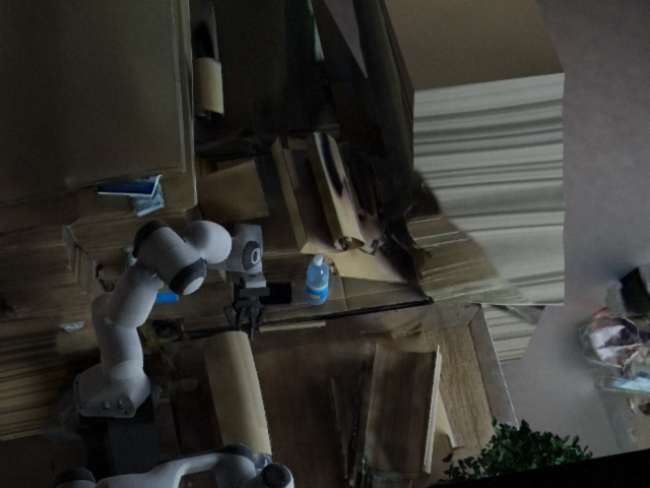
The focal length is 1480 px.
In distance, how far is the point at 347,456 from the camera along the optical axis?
417.4 cm

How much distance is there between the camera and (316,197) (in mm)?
4354

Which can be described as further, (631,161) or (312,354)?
(631,161)

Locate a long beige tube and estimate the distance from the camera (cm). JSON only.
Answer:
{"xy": [229, 375], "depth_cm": 423.2}

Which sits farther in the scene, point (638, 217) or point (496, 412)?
point (638, 217)

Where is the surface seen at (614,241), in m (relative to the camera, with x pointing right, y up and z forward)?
(1.046, 0.009, 5.340)

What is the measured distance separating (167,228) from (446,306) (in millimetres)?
1063

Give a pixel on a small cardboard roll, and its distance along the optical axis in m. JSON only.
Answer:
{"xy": [205, 87], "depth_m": 4.426}

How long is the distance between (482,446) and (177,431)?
34.89 inches

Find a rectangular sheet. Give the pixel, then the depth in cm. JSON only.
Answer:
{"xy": [398, 475], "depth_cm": 421.1}

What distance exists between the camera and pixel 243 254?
4.164m

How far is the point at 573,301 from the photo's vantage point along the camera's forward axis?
17.114ft

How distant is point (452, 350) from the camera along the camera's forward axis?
4.453m

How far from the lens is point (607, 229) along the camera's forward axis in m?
5.366

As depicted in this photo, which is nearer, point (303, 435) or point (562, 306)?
point (303, 435)

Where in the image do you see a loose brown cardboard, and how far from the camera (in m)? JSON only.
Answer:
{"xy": [221, 192], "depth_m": 4.332}

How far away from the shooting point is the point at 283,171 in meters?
4.280

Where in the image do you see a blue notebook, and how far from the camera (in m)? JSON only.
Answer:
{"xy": [146, 188], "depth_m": 4.229}

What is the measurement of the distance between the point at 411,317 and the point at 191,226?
92.1 cm

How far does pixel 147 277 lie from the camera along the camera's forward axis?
3.813 m

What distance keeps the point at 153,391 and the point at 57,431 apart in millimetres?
370

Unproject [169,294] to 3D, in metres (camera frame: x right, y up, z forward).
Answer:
(-0.461, -0.149, 4.379)

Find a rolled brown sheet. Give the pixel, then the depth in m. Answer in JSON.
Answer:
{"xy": [309, 199], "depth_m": 4.338}
